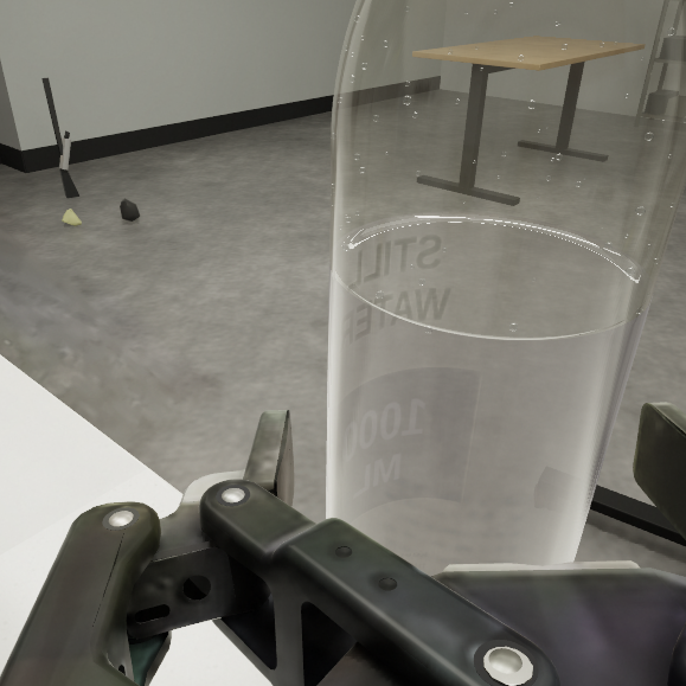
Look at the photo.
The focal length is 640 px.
Query: Estimate the camera's range to the point at <147, 370>. Answer in a sentence.
Result: The point at <147, 370> sits about 2.03 m away.
Query: Checking: how far is the point at <166, 478> from the point at <202, 467>? Tell me briefly.
Result: Somewhere around 0.09 m.
Query: Give me the depth of the point at <294, 361>. Answer in a sentence.
Result: Its depth is about 2.09 m.
Query: Depth of the point at <429, 656> from the viewer? Tell me briefly.
Result: About 0.07 m.
Query: How far is the point at <513, 633> from where the picture was taken? Tell me briefly.
Result: About 0.08 m from the camera.
Query: How far into the scene is the point at <353, 658>, counting from the camera? Answer in a sentence.
Result: The depth is 0.08 m.
Query: How far is the point at <429, 656> located from the point at <294, 361>? Tell me briefly.
Result: 2.03 m
